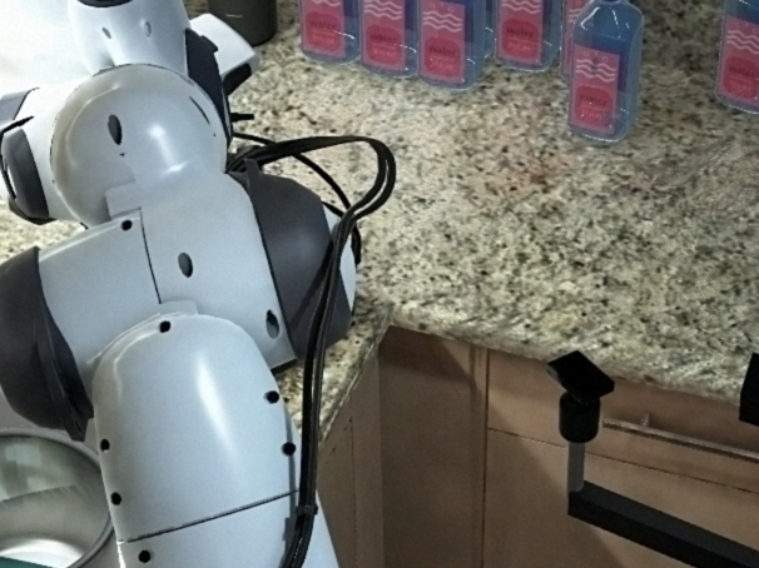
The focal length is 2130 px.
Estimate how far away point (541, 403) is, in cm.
202.6
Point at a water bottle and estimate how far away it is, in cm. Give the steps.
Pixel: (606, 46)
Edges: (570, 67), (639, 72)
Size in pixels = √((639 − 570)² + (72 − 67)²) = 69 px
True size ≈ 7.2 cm
Depth = focal length × true size / size in pixels = 2130 × 7.2 / 69 = 222.3 cm
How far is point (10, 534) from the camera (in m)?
1.94
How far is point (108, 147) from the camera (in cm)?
123.3
